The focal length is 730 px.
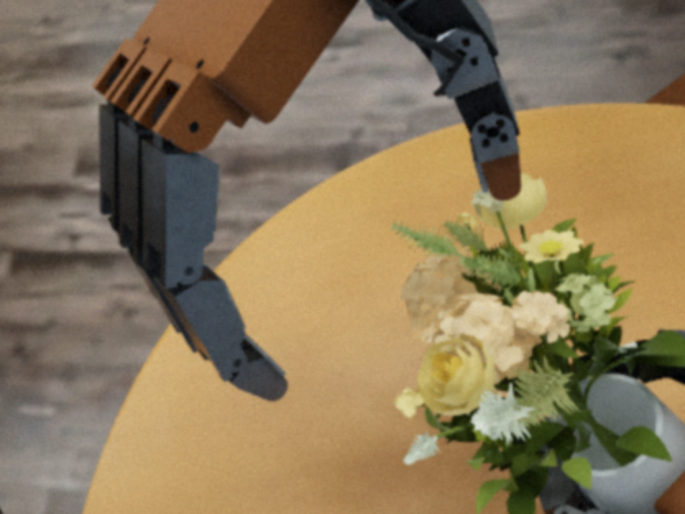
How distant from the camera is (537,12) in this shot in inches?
73.31

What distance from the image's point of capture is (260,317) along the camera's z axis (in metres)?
0.776

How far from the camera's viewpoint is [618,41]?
1.780 meters

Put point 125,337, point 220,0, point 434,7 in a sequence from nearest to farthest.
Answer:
1. point 434,7
2. point 220,0
3. point 125,337

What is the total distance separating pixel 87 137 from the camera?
1.931m

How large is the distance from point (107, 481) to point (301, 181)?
1.117 metres

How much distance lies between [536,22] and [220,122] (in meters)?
1.698

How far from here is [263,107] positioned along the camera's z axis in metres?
0.325

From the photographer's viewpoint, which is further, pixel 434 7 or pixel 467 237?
pixel 467 237

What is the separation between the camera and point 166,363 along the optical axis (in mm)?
769

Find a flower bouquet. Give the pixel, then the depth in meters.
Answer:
(487, 316), 0.412 meters

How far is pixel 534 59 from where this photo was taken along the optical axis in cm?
179.7

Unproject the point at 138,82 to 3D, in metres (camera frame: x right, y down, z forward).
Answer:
(-0.100, -0.086, 0.353)

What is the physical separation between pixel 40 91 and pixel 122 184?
1.883m

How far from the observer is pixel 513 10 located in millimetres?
1878

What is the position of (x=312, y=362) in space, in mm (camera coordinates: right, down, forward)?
(-31, 108, 744)

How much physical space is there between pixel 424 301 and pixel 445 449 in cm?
27.5

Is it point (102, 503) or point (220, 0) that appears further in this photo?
point (102, 503)
